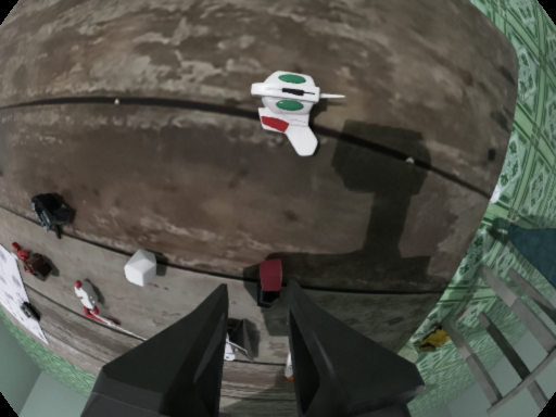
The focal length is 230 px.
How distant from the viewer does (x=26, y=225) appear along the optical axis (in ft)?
0.351

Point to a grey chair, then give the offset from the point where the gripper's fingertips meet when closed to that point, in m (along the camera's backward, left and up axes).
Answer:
(476,369), offset (-0.287, -0.637, -0.468)

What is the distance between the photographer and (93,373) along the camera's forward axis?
199mm

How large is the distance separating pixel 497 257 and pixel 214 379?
950 mm

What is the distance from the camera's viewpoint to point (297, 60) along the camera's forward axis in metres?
0.086

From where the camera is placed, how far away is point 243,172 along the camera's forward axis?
0.104m

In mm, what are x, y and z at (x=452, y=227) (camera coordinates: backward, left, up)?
(-124, -118, -13)

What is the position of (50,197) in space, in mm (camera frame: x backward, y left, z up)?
(-95, 146, 7)

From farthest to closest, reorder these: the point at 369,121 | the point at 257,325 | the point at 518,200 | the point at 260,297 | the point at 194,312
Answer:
1. the point at 518,200
2. the point at 257,325
3. the point at 260,297
4. the point at 369,121
5. the point at 194,312

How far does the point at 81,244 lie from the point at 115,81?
0.355 feet

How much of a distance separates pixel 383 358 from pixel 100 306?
7.99 inches

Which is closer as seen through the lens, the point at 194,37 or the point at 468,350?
the point at 194,37

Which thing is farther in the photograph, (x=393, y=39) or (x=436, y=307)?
(x=436, y=307)

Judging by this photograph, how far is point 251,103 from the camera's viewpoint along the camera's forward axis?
9.3cm

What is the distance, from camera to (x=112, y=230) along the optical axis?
112 mm

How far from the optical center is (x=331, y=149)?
10.2 cm

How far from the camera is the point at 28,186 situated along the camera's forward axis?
0.314 feet
